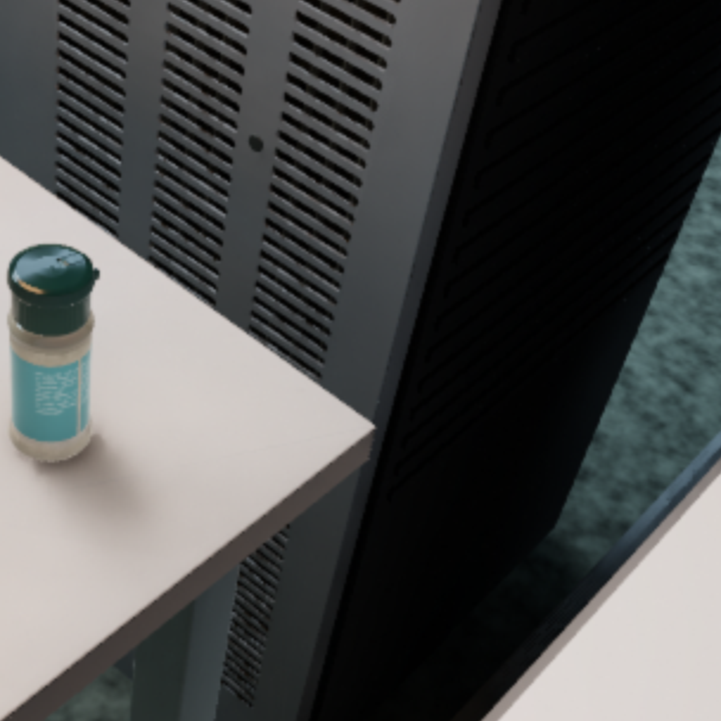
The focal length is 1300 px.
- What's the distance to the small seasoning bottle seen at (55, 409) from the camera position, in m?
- Maybe 0.579 m.
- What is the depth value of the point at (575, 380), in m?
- 1.295 m from the camera.
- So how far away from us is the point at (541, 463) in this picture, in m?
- Roughly 1.374 m.
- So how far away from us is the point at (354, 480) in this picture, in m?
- 0.972 m from the camera.
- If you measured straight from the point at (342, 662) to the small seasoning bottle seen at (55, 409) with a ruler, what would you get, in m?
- Roughly 0.661 m.
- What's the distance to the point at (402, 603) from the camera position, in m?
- 1.231 m or so.
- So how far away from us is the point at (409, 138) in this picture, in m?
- Somewhere near 0.784 m.
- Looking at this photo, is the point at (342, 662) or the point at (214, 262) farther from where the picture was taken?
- The point at (342, 662) is more distant.
